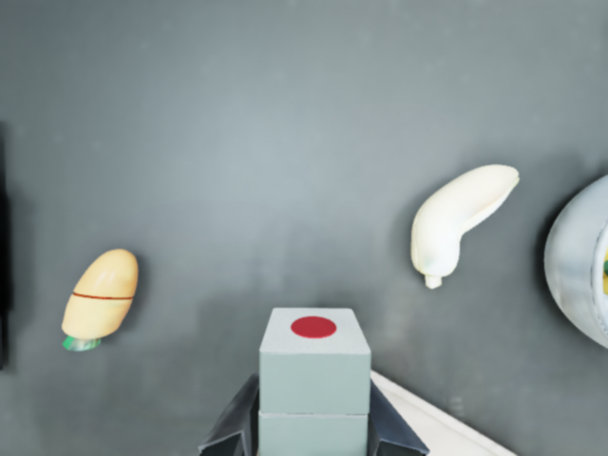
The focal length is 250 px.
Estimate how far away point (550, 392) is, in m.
0.187
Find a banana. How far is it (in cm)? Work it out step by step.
Location: (430, 242)
Edge pixels: (415, 267), (491, 165)
Apparent size = √((491 − 415)² + (267 − 165)²) = 127 px
Actual size ≈ 7.8 cm
Distance = focal length × actual size ÷ apparent size = 250 × 7.8 ÷ 127 = 15.4 cm
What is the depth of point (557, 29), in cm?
16.9
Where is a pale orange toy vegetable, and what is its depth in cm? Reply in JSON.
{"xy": [81, 322], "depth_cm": 15.4}
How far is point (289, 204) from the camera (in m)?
0.180
